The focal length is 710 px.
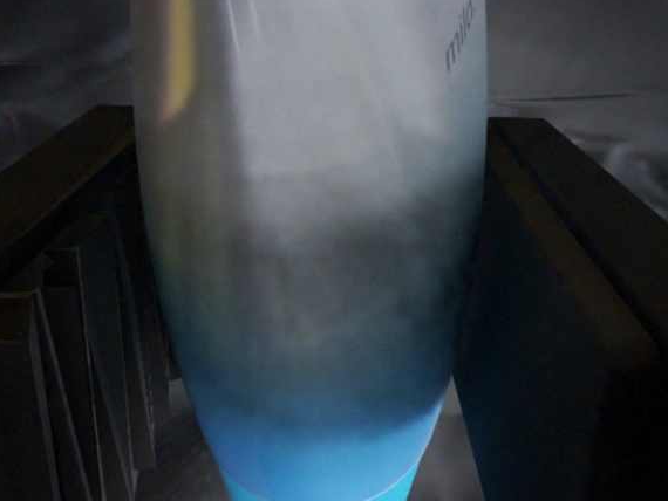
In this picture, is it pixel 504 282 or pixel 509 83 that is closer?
pixel 504 282

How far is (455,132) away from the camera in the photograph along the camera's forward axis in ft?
0.132

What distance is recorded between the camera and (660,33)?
0.217 m

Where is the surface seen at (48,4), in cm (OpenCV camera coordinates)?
(-7.6, -6.6, 18.9)

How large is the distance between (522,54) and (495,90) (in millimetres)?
14

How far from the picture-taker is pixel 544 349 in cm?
4.7

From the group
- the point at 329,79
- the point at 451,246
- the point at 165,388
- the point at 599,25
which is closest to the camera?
the point at 329,79

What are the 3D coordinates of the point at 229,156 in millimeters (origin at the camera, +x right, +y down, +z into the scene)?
(-4, -4, 28)

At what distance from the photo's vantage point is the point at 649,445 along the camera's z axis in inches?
1.50

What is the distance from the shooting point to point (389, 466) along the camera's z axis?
0.249 ft

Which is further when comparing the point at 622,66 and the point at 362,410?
the point at 622,66

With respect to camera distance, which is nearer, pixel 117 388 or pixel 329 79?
pixel 329 79

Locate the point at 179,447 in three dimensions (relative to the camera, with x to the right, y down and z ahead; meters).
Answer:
(-0.050, 0.064, 0.231)

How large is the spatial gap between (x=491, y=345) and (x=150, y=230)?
0.032 m

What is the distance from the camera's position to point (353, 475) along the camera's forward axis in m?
0.072

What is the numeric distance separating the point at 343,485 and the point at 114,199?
0.126ft

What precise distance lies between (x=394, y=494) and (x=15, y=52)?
172mm

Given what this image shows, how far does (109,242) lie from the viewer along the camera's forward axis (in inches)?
2.02

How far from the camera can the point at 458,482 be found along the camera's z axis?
0.243 meters

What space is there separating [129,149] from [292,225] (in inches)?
1.41

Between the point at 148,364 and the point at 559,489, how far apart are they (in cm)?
3.9

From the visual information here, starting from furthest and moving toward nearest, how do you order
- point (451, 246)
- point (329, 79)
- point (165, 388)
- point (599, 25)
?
point (599, 25) > point (165, 388) > point (451, 246) > point (329, 79)

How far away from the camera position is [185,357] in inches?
2.29
